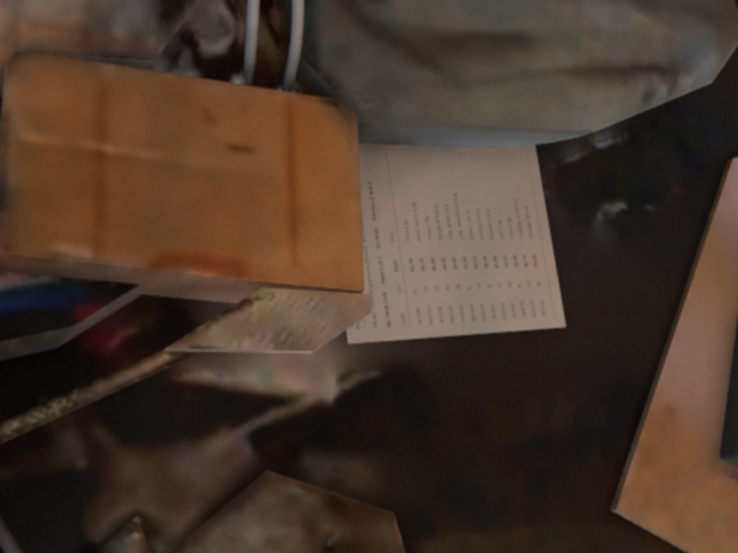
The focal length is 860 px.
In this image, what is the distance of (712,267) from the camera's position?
0.63 m

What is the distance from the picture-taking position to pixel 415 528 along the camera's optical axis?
490 millimetres

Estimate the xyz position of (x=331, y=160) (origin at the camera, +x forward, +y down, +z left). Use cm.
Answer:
(41.1, -5.5, 1.8)

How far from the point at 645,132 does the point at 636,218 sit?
0.07 meters

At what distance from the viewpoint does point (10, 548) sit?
353 millimetres

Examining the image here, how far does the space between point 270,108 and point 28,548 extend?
23.8 cm

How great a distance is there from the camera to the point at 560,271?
0.58 metres

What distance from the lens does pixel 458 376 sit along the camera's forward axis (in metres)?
0.52

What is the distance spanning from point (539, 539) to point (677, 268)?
0.736 feet

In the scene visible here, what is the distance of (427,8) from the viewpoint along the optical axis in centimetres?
42.7

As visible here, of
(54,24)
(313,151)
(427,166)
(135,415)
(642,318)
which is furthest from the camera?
(642,318)

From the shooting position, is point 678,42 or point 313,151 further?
point 678,42

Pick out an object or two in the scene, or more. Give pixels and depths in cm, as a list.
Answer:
- short stick (79, 396): 34.3 cm
- orange-brown box (224, 205): 38.1 cm

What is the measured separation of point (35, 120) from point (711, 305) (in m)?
0.47

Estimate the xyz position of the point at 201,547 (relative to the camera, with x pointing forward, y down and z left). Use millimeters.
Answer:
(404, 129, 79)

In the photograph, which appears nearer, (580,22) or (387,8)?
(387,8)

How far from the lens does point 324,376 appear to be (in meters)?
0.49

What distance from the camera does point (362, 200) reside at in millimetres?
520
